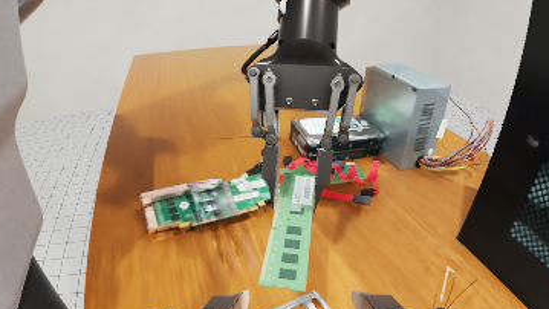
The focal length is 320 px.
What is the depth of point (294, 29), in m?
0.23
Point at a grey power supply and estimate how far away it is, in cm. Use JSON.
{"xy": [387, 94], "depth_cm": 54.0}
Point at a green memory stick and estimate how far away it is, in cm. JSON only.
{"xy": [283, 247], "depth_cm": 21.9}
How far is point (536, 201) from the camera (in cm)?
26.4
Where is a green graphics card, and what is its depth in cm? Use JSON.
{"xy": [198, 199], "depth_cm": 39.7}
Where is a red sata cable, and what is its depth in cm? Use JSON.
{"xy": [370, 176], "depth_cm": 46.6}
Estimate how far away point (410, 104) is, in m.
0.49
